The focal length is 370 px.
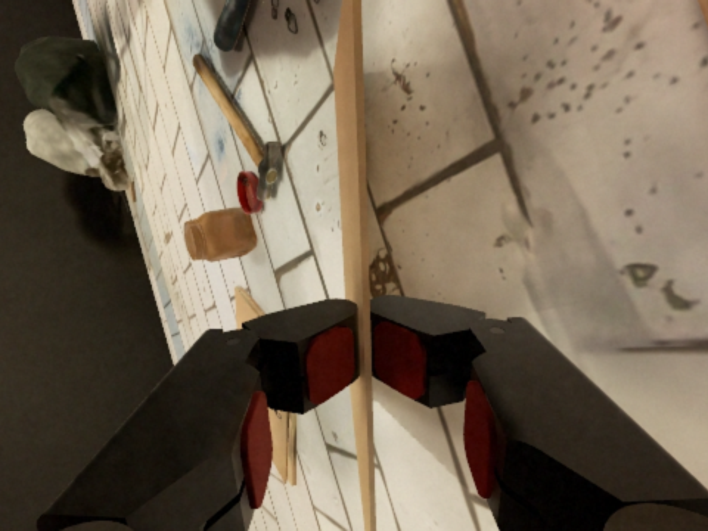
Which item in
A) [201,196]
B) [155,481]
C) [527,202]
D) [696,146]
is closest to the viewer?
[155,481]

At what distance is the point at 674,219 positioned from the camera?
0.174 metres

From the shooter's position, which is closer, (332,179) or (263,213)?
(332,179)

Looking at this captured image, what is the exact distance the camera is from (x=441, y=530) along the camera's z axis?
1.196ft

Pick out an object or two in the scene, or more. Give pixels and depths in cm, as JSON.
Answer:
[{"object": "red jar lid", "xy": [247, 201], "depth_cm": 56.9}, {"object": "orange-brown jar", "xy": [238, 233], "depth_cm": 55.2}, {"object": "tan board", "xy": [362, 236], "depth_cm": 14.4}, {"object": "dark blue screwdriver", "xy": [232, 16], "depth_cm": 43.3}, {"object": "hammer", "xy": [226, 106], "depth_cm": 51.6}]

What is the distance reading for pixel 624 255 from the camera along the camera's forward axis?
193mm

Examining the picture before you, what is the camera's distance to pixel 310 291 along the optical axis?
47.4 cm

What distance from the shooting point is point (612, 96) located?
0.182 metres

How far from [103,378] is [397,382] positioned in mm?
1904

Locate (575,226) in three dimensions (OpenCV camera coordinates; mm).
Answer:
(123, -22, 208)

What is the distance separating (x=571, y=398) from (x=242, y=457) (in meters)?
0.102

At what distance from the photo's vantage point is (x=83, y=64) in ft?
4.650

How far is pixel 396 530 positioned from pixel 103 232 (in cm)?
188.1

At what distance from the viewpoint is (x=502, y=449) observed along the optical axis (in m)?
0.108

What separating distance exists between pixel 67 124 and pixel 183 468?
2002mm

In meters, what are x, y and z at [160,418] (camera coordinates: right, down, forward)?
(-0.060, 0.047, 0.111)

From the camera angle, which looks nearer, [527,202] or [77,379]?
[527,202]

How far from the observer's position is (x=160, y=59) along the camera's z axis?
800 mm
